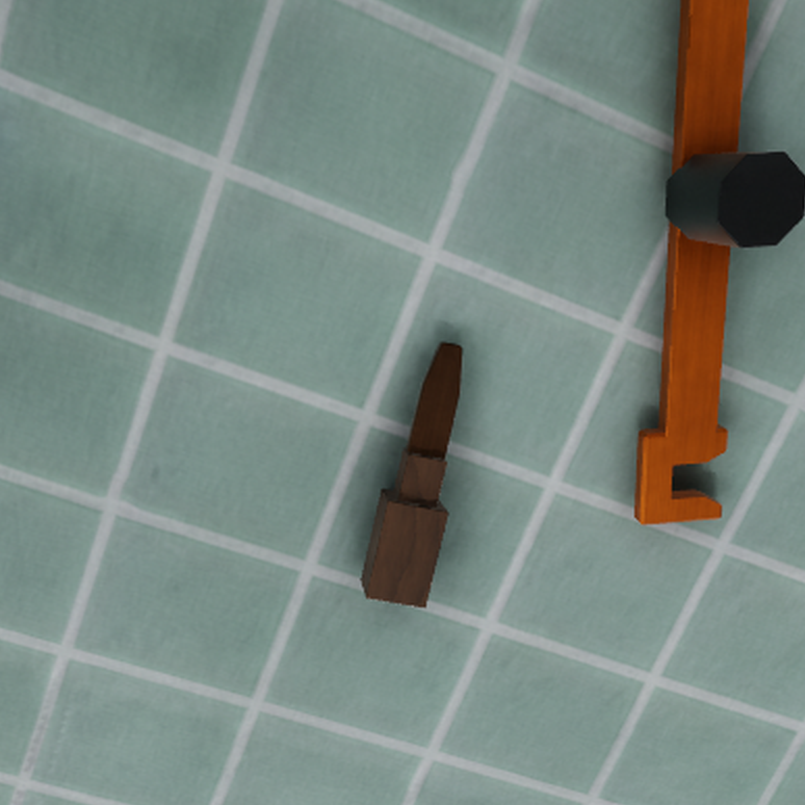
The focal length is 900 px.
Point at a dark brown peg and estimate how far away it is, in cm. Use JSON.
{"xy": [400, 552], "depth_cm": 20.0}
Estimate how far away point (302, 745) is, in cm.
22.9
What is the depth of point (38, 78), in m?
0.176
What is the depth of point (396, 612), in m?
0.220
